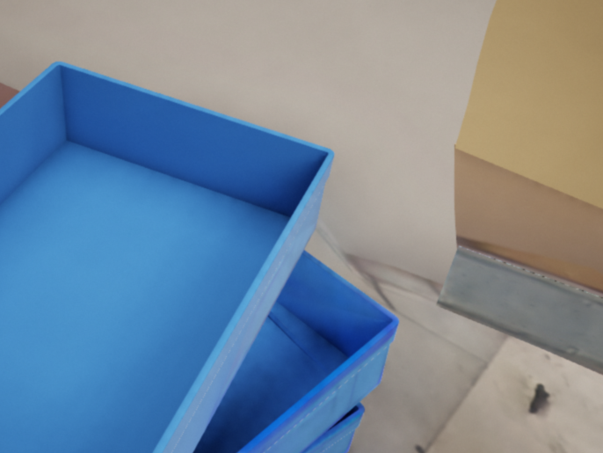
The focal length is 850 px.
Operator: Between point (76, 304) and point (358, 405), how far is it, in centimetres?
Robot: 29.4 cm
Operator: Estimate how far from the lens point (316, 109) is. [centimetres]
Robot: 137.0 cm
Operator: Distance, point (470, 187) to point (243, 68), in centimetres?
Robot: 68.5 cm
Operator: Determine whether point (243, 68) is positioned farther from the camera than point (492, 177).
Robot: yes
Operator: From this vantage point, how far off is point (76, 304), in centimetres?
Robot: 77.5 cm
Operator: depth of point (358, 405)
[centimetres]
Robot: 85.6 cm
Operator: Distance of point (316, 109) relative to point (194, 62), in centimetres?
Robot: 23.4 cm
